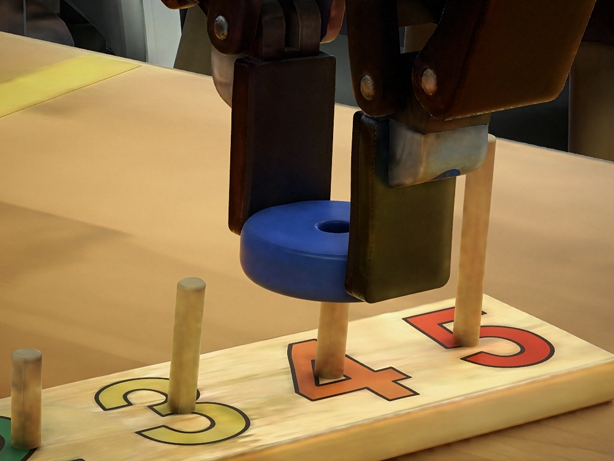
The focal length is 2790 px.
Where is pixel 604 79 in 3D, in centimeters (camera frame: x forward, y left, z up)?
(100.9, -10.7, 5.4)

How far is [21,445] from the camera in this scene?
605mm

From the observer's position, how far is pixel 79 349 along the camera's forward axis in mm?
697

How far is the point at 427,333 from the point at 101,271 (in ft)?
0.365

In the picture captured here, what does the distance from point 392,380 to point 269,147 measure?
0.099 metres

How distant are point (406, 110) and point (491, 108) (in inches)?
0.80

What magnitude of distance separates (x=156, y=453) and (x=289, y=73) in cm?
9.3

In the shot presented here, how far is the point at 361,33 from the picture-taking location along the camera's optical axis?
0.527 m

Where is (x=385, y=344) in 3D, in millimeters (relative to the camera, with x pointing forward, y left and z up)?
(674, -19, -27)

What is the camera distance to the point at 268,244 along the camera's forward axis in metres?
0.555

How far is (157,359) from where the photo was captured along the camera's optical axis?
692 millimetres

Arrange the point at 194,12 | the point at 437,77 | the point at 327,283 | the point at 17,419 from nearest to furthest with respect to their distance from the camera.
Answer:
the point at 437,77
the point at 327,283
the point at 17,419
the point at 194,12

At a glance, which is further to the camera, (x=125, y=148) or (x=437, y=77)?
(x=125, y=148)

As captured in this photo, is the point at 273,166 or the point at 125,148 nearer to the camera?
the point at 273,166

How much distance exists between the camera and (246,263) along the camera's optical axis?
0.561 meters

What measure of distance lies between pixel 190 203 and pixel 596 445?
0.197m

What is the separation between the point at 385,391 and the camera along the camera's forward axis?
64.5cm

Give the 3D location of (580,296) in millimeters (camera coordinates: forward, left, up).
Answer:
(746, -73, -18)

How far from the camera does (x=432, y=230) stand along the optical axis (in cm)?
54.9

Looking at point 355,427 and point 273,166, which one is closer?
point 273,166

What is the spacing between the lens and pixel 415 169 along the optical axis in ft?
1.735

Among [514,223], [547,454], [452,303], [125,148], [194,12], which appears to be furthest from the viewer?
[194,12]

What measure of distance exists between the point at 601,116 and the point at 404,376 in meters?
0.374
